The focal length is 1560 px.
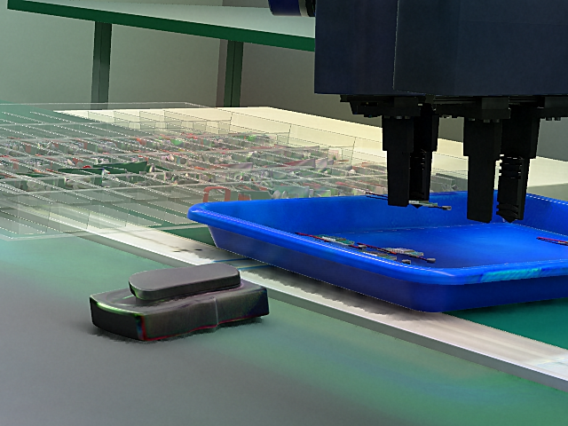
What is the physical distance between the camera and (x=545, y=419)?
738 mm

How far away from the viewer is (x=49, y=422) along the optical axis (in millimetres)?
680

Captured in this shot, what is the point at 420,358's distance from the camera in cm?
83.3

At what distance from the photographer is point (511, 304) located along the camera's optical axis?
3.132ft

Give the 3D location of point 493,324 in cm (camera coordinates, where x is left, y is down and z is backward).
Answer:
(-12.1, 6.4, -89.9)

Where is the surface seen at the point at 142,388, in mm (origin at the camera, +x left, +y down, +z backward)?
(67, 83, -742)

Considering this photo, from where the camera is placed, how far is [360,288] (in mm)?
946

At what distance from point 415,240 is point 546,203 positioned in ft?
0.492

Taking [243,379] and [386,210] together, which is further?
[386,210]

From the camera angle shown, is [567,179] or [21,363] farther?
[567,179]

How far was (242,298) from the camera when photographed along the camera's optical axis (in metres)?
0.878

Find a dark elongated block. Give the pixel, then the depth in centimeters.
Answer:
(199, 289), 86.3 centimeters

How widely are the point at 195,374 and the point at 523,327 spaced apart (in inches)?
8.64

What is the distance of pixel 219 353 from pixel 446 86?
0.198m

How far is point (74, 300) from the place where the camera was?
910mm

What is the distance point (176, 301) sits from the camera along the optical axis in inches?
33.38

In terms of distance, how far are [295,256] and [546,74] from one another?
196mm

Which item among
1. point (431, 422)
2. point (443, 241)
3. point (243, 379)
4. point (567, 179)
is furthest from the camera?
point (567, 179)
